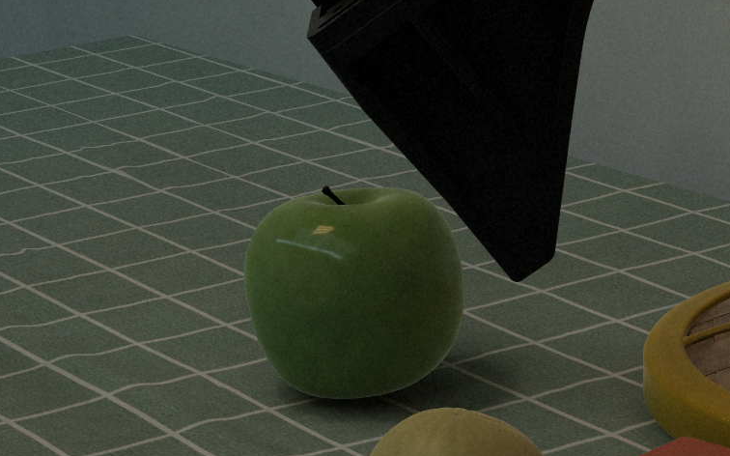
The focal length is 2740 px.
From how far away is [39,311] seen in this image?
3.560 ft

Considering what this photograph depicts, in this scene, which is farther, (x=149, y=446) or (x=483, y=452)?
(x=149, y=446)

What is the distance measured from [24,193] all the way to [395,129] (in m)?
0.624

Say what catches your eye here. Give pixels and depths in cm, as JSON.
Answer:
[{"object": "green apple", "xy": [350, 286], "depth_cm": 93.2}]

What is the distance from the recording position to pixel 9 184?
1.276 m

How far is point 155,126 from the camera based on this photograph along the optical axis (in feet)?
4.508

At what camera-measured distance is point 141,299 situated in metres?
1.095

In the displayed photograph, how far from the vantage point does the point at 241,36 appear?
149.5 cm

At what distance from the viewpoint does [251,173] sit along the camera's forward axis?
1278 millimetres

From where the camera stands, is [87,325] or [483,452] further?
[87,325]

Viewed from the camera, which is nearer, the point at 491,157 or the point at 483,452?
the point at 491,157

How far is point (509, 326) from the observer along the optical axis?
41.08 inches

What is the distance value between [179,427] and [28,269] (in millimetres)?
214

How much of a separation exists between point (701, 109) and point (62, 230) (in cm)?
28.5

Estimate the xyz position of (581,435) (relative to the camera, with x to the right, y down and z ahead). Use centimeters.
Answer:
(7.3, 7.0, 92.7)

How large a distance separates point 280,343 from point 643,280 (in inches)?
7.80

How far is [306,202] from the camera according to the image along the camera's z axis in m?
0.960

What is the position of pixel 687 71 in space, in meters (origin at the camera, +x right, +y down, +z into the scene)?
(0.142, -0.069, 1.203)
